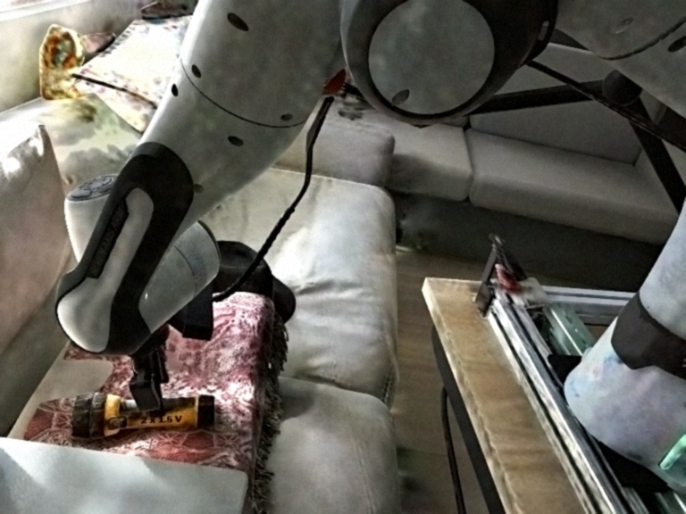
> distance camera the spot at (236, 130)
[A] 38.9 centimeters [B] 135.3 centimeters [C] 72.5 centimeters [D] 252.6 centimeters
A
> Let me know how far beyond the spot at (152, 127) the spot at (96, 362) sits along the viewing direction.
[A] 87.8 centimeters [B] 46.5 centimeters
B
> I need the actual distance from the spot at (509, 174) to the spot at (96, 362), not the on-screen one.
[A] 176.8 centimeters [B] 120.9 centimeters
A
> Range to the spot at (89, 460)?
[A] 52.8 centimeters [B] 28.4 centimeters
A
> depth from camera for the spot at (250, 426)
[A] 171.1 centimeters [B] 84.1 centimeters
B
